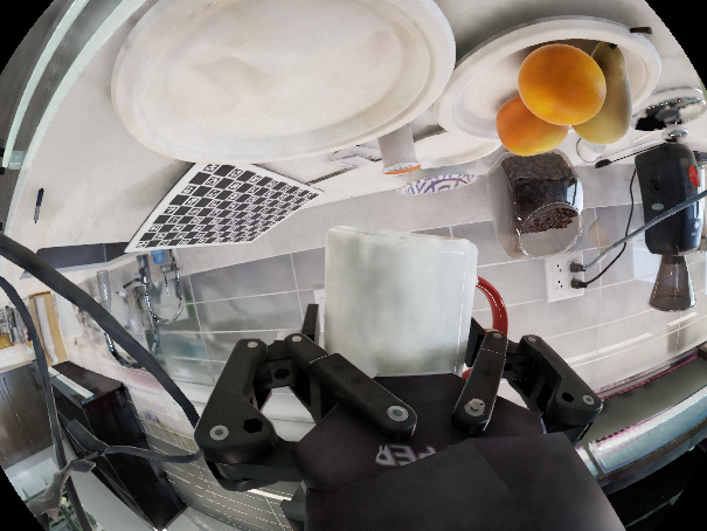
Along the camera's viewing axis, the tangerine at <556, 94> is 11.0 centimetres out.
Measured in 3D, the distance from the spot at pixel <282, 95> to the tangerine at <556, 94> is 18.3 centimetres.
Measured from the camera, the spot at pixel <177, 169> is 24.3 centimetres away.
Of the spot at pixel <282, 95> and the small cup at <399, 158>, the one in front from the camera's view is the spot at pixel <282, 95>.
